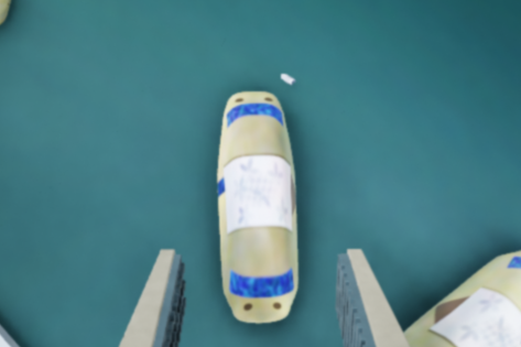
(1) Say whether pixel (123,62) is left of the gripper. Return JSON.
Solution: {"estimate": true}
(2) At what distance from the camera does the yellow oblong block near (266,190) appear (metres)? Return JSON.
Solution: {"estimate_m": 0.217}
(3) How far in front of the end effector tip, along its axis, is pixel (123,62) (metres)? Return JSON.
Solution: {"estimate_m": 0.103}
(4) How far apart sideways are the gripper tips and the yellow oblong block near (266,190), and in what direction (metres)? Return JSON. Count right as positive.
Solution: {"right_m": 0.002}
